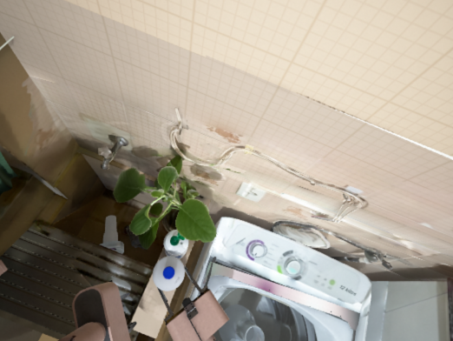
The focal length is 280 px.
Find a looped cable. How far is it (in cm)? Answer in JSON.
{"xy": [347, 193], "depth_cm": 67.9}
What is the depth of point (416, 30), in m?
0.326
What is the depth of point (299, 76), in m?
0.442
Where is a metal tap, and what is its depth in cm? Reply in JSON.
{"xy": [104, 165], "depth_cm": 85.0}
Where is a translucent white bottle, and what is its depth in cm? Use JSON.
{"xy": [163, 283], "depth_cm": 75.8}
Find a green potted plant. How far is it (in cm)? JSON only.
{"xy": [190, 219], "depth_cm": 66.8}
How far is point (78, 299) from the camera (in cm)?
49.7
